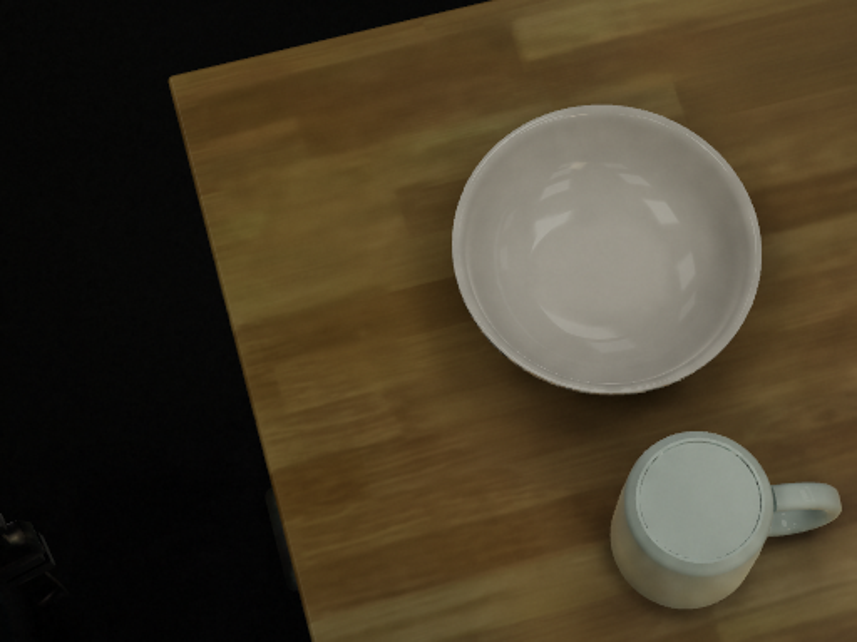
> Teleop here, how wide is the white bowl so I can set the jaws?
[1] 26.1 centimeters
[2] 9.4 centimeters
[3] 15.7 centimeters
3
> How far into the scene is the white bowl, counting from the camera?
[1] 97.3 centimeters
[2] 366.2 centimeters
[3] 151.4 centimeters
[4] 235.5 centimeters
1
